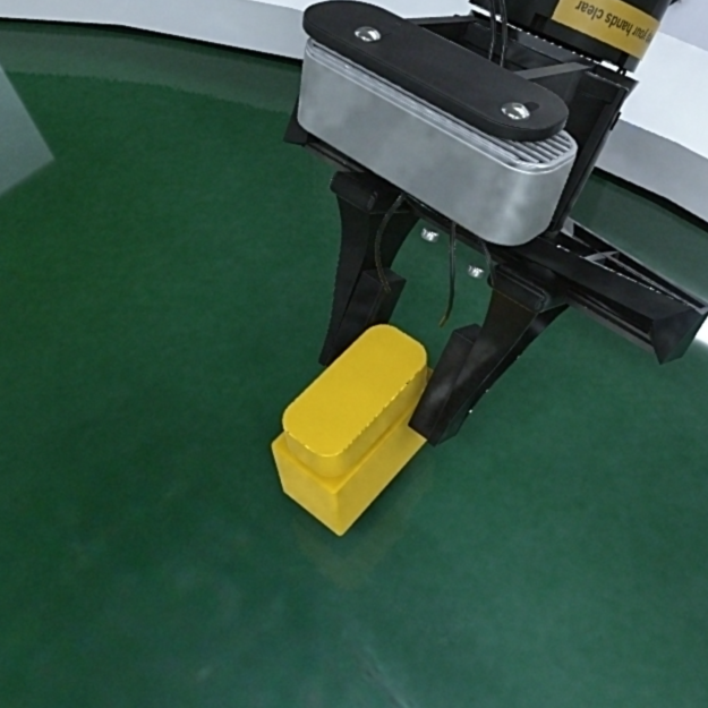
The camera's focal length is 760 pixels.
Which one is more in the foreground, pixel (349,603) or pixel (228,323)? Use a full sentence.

Of pixel (349,603) and pixel (228,323), the shallower in depth is pixel (349,603).

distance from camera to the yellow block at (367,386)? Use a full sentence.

The yellow block at (367,386) is at a depth of 27.1 centimeters.

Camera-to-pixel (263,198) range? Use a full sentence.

Measured from the camera, pixel (263,198) is 42.8 centimeters away.

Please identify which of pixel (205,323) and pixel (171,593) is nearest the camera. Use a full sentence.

Of pixel (205,323) and pixel (171,593), the lower depth value goes to pixel (171,593).

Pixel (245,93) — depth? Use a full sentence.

The camera's distance to pixel (245,93) comes out to 48.4 centimeters.

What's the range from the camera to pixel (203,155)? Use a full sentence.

The range from the camera to pixel (203,155) is 45.1 centimeters.

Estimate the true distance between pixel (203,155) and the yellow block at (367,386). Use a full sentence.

A straight line from pixel (203,155) to the yellow block at (367,386) would be 24.1 centimeters long.

